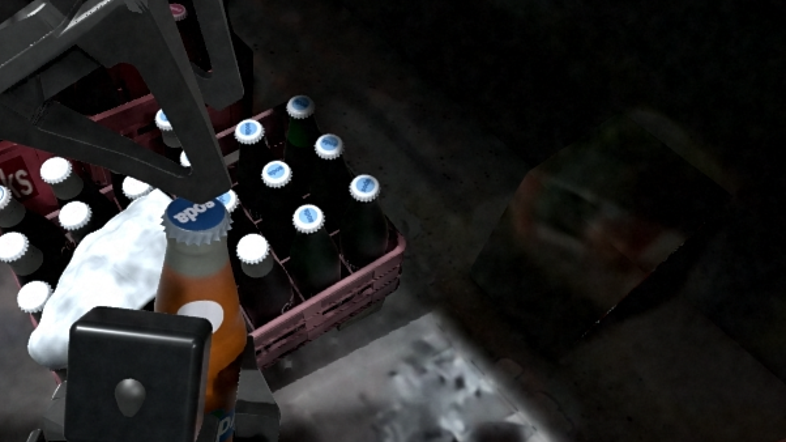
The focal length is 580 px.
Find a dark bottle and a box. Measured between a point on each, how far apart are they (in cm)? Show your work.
Dark bottle: at (354, 225), depth ≈ 60.1 cm
Box: at (577, 237), depth ≈ 65.3 cm
Gap in the image plane ≈ 25.1 cm
Depth gap = 65.3 - 60.1 = 5.2 cm
Distance = sqrt(gap in the image plane^2 + depth gap^2) = sqrt(25.1^2 + 5.2^2) = 25.6 cm
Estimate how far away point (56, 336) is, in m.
0.47
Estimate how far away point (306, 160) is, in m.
0.66
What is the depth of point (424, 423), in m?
0.72
